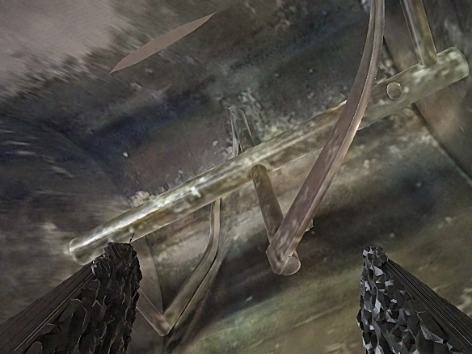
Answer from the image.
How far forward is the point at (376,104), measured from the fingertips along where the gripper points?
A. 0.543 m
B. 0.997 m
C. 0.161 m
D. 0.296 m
D
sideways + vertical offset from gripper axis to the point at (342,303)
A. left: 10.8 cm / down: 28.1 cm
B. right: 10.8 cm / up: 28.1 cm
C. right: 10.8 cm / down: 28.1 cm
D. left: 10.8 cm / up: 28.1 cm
C
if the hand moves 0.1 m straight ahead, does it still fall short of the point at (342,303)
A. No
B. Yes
B
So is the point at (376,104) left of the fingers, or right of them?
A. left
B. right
B
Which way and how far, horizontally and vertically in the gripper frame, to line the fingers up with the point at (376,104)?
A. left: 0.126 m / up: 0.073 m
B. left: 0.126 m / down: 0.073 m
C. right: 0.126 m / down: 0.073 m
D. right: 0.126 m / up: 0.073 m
C
